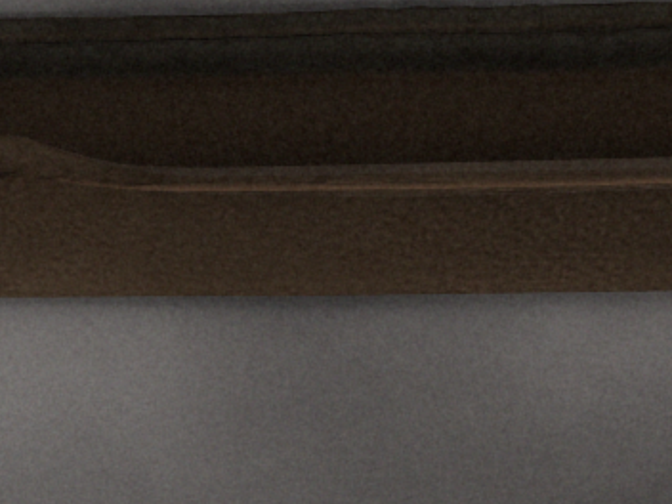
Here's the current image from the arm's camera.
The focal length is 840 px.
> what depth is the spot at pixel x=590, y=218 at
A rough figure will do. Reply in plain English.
The camera sees the spot at pixel x=590, y=218 at a depth of 24 cm.
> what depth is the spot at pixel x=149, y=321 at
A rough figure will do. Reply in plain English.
The camera sees the spot at pixel x=149, y=321 at a depth of 27 cm.
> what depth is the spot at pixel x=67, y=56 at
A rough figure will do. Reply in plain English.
The camera sees the spot at pixel x=67, y=56 at a depth of 23 cm.
